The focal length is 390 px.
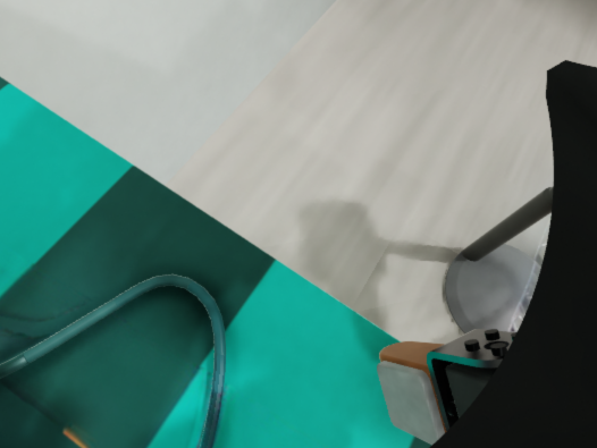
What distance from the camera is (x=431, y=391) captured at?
11.3cm

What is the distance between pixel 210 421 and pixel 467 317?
0.879 metres

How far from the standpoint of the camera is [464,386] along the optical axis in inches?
3.99

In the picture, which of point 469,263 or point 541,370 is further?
point 469,263

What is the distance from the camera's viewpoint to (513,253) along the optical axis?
0.969m

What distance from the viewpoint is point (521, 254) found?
0.971 m

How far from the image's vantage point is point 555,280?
15 mm

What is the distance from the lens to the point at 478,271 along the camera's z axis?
0.938 metres

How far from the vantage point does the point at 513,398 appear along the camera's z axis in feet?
0.050

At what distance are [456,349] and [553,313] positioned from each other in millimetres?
102

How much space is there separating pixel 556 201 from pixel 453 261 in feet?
3.403

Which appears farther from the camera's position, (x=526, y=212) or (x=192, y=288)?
(x=526, y=212)

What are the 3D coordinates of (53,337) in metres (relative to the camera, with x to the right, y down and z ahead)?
(-0.097, 0.045, 0.156)

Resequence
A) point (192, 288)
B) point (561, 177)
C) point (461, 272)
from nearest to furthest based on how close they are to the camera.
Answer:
1. point (561, 177)
2. point (192, 288)
3. point (461, 272)

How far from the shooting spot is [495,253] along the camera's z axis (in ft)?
3.164

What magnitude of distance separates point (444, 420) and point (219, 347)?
92 mm

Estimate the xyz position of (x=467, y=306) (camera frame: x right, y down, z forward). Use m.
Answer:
(0.402, 0.198, 0.910)

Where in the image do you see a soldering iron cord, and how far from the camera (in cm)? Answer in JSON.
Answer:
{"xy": [0, 372], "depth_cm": 14.5}
